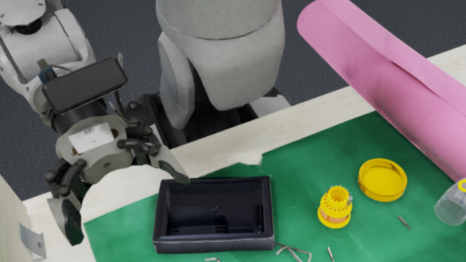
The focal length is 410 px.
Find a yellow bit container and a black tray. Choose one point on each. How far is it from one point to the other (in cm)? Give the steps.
Yellow bit container: pixel (330, 212), depth ≈ 62.4 cm
Black tray: pixel (227, 209), depth ≈ 67.2 cm
Gap in the image plane ≈ 16.0 cm
Depth gap = 67.2 − 62.4 = 4.8 cm
Distance = √(gap in the image plane² + depth gap²) = √(16.0² + 4.8²) = 16.7 cm
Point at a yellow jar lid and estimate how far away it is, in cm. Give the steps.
Pixel: (382, 192)
Edge pixels: (358, 174), (406, 186)
Span in pixels = √((406 − 358)² + (186 − 174)²) = 49 px
Physical span ≈ 7.9 cm
Distance from the camera = focal length × physical span ÷ span in pixels = 410 × 7.9 ÷ 49 = 66.1 cm
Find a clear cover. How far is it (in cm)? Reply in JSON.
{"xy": [452, 200], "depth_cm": 61.2}
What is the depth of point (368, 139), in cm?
75.7
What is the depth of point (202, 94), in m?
0.842
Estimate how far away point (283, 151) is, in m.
0.746
